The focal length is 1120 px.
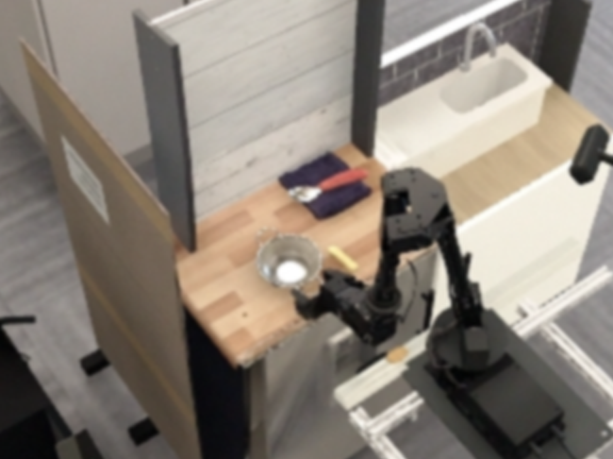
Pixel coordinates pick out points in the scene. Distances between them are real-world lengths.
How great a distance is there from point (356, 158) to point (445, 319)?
16.13 inches

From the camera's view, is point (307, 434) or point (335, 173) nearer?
point (335, 173)

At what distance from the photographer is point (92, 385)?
2248mm

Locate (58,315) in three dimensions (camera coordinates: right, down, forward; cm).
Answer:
(-51.2, 17.8, 235.4)

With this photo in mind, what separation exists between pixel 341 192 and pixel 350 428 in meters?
0.494

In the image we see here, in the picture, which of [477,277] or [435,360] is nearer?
[435,360]

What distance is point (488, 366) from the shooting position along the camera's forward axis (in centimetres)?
146.1

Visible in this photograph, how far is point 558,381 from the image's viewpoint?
60.83 inches

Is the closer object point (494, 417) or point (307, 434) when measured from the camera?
point (494, 417)

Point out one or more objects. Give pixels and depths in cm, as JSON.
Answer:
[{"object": "purple folded towel", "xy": [326, 200], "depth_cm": 175.1}, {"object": "silver metal container", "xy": [296, 256], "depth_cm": 168.8}]

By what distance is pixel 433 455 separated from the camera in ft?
7.047

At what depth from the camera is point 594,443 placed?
1.485 m

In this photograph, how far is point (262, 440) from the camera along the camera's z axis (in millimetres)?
2140

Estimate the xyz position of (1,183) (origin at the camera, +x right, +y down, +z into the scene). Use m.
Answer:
(-0.693, -0.105, 2.582)

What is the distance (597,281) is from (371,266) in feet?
1.113

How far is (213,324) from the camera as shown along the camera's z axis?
1.617 meters

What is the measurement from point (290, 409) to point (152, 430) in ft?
1.430

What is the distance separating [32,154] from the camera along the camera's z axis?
2640mm
